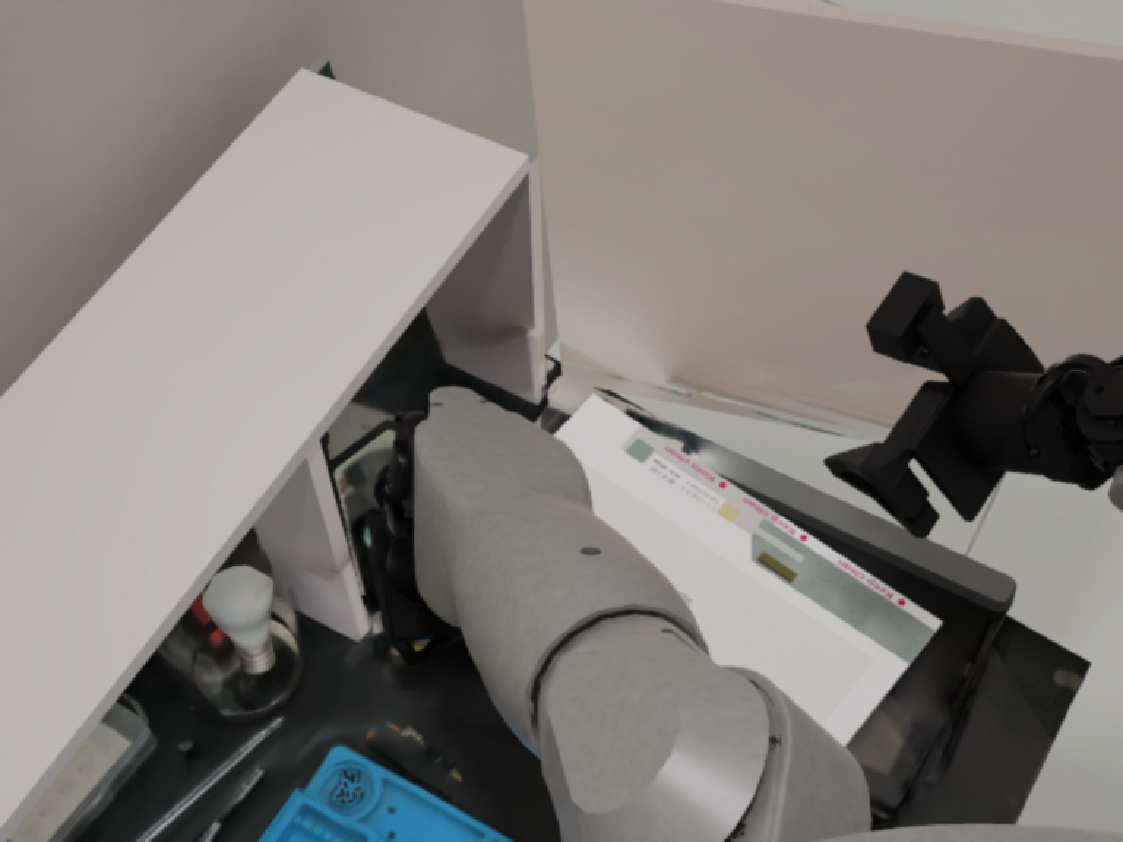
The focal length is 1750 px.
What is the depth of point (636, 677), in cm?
72.0
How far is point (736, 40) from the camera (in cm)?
106.3
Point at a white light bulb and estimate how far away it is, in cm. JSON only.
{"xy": [244, 620], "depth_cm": 124.9}
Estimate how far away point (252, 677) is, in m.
1.261
